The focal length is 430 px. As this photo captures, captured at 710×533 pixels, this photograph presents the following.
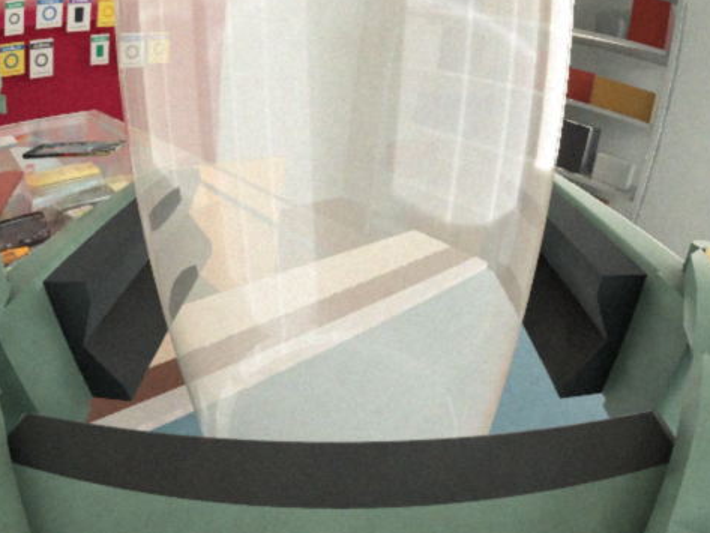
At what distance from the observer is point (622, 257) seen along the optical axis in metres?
0.051

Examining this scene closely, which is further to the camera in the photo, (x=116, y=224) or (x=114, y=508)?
(x=116, y=224)

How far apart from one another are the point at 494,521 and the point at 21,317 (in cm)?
5.5

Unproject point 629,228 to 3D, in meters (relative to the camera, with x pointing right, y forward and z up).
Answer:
(0.042, 0.057, 0.006)

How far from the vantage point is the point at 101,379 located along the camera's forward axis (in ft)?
0.181

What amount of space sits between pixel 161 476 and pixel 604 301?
5.2 centimetres

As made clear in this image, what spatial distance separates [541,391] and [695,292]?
181 mm

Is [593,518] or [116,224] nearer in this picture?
[593,518]

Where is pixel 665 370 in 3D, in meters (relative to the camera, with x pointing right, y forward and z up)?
(0.038, 0.042, -0.013)

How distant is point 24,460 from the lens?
2.3 centimetres

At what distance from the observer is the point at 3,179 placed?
1.351ft

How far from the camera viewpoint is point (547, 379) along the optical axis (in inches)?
7.97

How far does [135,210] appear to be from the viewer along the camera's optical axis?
0.068 m

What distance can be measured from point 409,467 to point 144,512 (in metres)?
0.017

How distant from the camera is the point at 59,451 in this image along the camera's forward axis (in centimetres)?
2.4

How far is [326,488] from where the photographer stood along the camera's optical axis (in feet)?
0.077

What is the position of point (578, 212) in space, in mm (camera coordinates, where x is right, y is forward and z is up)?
(37, 65, 9)

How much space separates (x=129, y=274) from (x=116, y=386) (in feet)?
0.062

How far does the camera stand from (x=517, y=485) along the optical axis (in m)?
0.023

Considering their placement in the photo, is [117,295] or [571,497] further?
[117,295]

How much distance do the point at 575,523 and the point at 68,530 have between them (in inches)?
1.20
